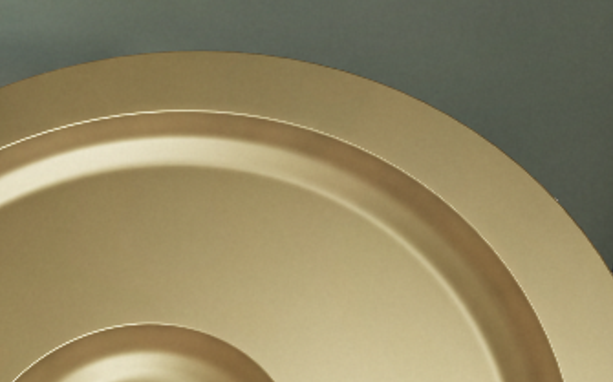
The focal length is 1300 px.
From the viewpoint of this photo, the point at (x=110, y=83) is 6 in away.
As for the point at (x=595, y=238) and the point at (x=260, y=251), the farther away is the point at (x=595, y=238).
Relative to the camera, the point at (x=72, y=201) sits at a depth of 6 in.
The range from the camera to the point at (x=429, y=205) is 6 in.
